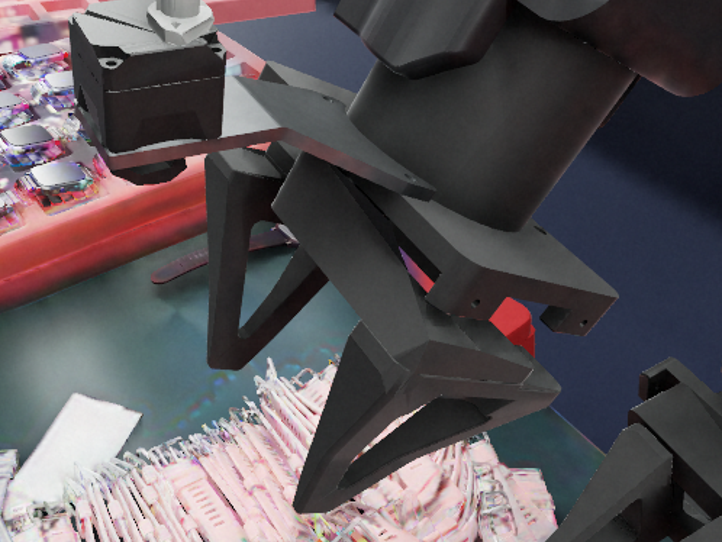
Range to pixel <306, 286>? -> 28.1 cm
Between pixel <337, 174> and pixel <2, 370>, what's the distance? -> 45.0 cm
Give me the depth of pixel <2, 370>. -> 56.1 cm
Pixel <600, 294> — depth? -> 21.1 cm
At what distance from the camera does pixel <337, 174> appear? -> 20.7 cm
